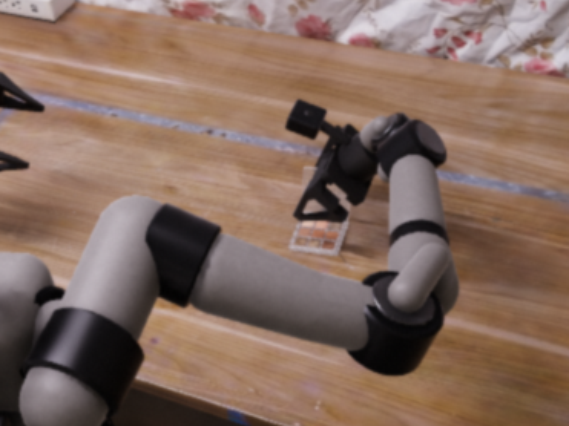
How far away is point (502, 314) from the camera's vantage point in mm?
1441

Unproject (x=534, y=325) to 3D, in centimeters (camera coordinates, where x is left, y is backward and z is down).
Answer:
(-30.5, -142.3, 13.8)

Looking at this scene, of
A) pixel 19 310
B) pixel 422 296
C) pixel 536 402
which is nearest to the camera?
pixel 19 310

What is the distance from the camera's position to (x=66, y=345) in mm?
999

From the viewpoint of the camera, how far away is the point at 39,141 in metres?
1.80

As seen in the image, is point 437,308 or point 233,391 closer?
point 437,308

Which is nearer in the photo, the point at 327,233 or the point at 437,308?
the point at 437,308

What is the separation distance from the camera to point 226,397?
1.39 metres

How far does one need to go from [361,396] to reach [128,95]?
28.73 inches

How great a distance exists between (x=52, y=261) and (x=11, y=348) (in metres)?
0.58

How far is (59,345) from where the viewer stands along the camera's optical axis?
3.283 feet

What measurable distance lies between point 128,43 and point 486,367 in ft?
3.01

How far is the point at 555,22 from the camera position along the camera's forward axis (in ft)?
5.65

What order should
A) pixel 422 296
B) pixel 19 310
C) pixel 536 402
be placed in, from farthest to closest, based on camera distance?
pixel 536 402
pixel 422 296
pixel 19 310

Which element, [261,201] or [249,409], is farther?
[261,201]

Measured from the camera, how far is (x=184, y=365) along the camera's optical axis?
4.704ft

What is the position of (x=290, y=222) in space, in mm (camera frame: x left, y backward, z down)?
(-8, -1604, 14)

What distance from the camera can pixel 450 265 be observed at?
1178mm

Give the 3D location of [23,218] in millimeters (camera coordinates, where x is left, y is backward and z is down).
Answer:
(383, -1672, 8)

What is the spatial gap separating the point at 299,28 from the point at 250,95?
0.17 metres

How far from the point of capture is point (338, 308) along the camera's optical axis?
3.584 ft

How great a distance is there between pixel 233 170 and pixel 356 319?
2.105 feet

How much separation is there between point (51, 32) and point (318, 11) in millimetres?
494
